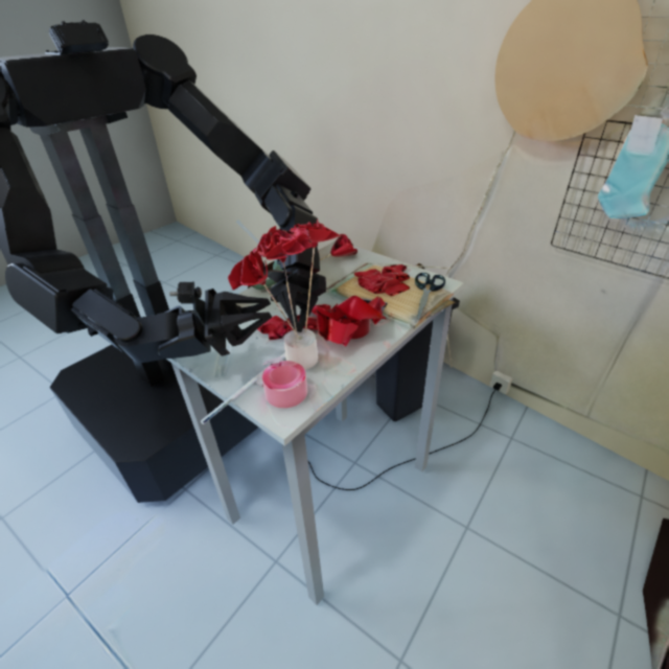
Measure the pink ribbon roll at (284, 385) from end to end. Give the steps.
Physical size ≈ 8.3 cm
Endpoints: (284, 360), (284, 407)
Apparent size = 407 − 360 = 47 px
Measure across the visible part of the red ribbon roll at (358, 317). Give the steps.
Physical size ≈ 12.9 cm
Endpoints: (317, 331), (381, 310)
Apparent size = √((381 − 317)² + (331 − 310)²) = 67 px
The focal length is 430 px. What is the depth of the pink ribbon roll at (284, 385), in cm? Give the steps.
Distance from the camera = focal length × physical size / apparent size = 430 × 8.3 / 47 = 75.9 cm
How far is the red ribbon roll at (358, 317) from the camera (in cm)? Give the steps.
Distance from the camera = focal length × physical size / apparent size = 430 × 12.9 / 67 = 82.8 cm
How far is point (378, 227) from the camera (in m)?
1.789
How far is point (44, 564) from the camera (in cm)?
124.0
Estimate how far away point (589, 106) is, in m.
1.033
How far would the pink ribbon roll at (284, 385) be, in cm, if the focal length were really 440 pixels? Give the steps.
Distance from the camera = focal length × physical size / apparent size = 440 × 8.3 / 47 = 77.7 cm
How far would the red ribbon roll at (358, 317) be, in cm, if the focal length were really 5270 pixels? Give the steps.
Distance from the camera = focal length × physical size / apparent size = 5270 × 12.9 / 67 = 1014.7 cm
